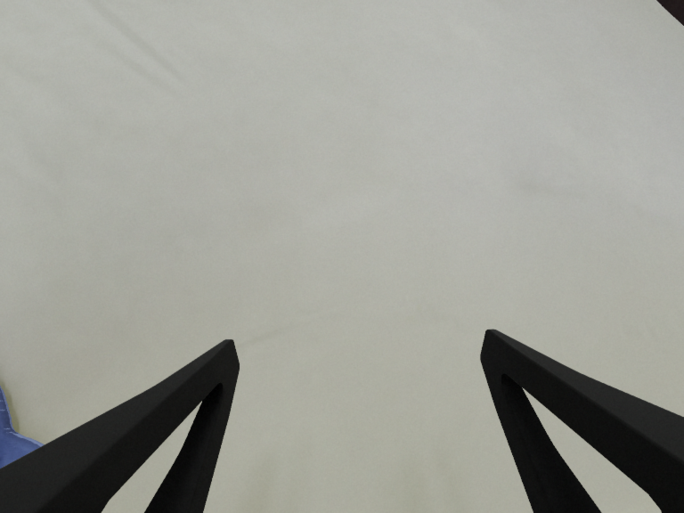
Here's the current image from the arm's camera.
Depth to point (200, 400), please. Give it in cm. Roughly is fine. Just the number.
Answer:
9
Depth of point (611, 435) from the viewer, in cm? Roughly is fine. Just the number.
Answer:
6
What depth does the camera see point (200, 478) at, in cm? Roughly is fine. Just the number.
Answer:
9
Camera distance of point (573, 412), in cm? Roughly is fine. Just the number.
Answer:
7
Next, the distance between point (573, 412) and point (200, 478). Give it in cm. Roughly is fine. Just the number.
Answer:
10
